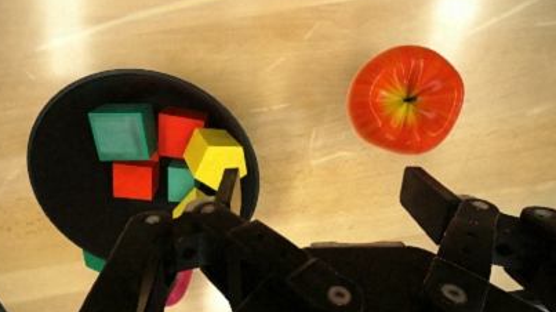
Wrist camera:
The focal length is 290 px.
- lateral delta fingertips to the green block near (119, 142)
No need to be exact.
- 14 centimetres to the left
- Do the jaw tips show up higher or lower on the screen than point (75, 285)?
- higher
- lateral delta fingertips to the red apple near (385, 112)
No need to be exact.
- 5 centimetres to the right
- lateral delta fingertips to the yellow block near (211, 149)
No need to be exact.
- 7 centimetres to the left
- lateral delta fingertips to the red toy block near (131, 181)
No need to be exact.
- 15 centimetres to the left
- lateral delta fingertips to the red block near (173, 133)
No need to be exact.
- 10 centimetres to the left
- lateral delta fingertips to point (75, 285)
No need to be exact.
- 25 centimetres to the left
